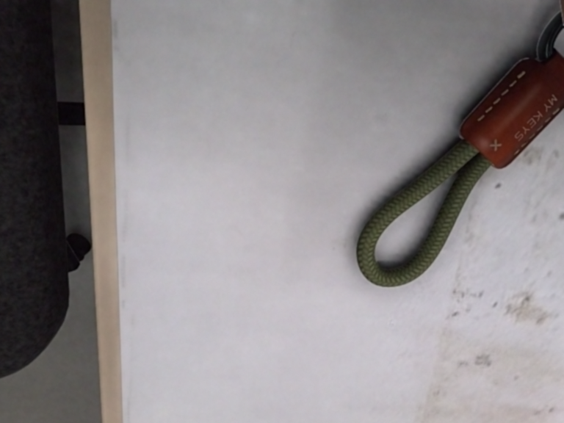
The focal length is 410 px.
Please tell me whether pixel (57, 156) or the keychain @ (525, 92) is farther from the camera.
Answer:
pixel (57, 156)
what's the real distance the keychain @ (525, 92) to pixel (520, 74)
(Unit: centimeters) Just the number.
Answer:
0.6
Camera distance of pixel (12, 92) in centimeters? Just the number.
Answer:
32.5
Give me the direct distance from pixel (76, 235) to pixel (57, 156). (Unit: centimeters) Just the number.
Answer:
45.9
